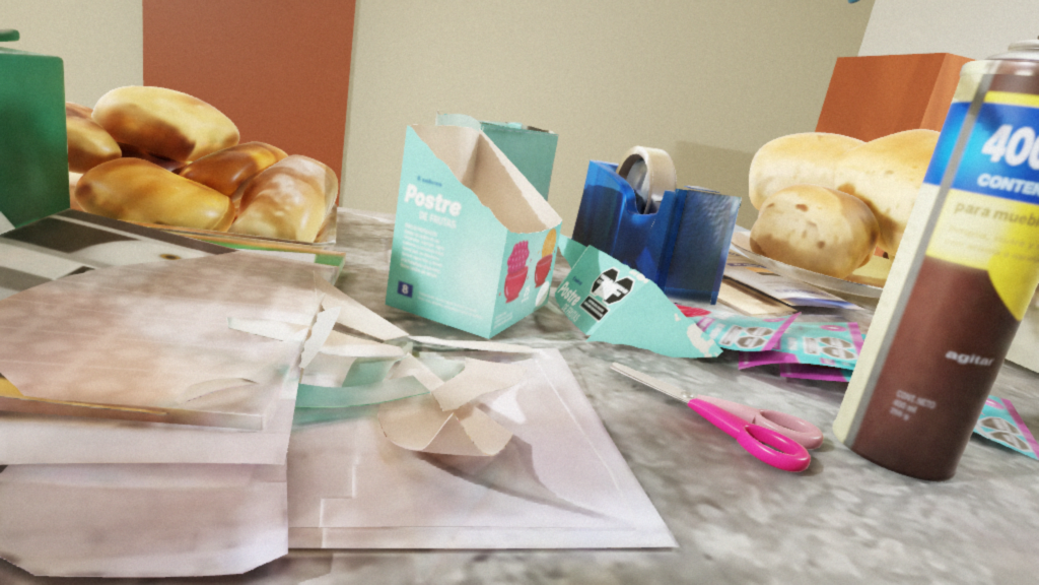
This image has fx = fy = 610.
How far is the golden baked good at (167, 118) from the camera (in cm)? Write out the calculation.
Physical size: about 5.5 cm
Endpoints: (157, 153), (176, 91)
Apparent size = sqrt((176 - 157)^2 + (153 - 91)^2) = 65 px
Distance = focal length * physical size / apparent size = 610 * 5.5 / 65 = 51.6 cm
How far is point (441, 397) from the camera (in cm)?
28.9
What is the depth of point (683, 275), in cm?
55.2
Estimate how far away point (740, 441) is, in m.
0.315
